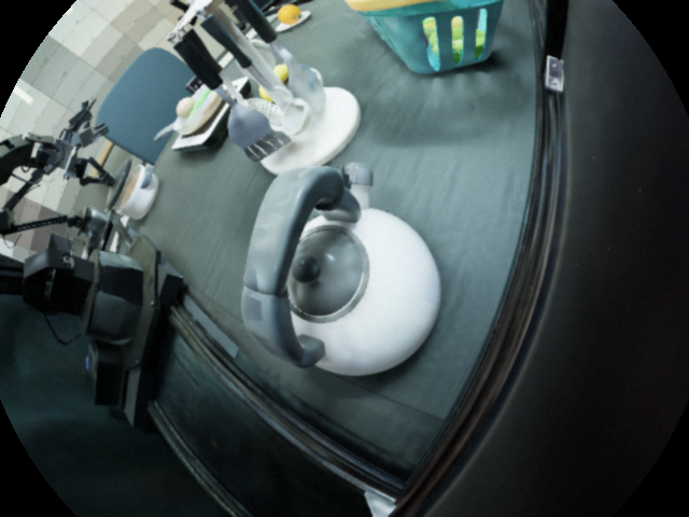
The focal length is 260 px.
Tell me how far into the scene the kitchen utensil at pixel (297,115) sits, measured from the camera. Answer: 0.241m
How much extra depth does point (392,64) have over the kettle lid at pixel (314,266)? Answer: 0.148m
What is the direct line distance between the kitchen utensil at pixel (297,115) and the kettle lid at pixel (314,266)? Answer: 0.199m
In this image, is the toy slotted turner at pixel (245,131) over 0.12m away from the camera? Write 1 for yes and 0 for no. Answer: 1
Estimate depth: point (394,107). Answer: 0.248m
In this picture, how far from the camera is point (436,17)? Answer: 0.154m
